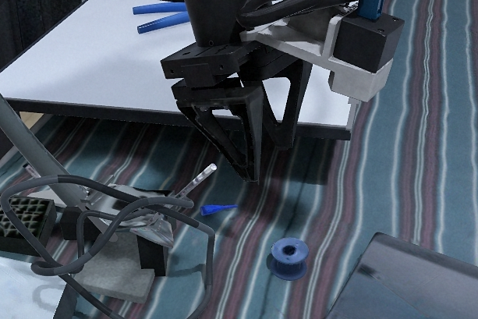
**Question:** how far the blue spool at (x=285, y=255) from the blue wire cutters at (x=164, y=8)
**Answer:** around 39.8 centimetres

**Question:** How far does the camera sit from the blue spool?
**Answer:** around 47.3 centimetres

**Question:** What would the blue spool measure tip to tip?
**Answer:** around 3.6 centimetres

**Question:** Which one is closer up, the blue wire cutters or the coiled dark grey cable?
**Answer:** the coiled dark grey cable

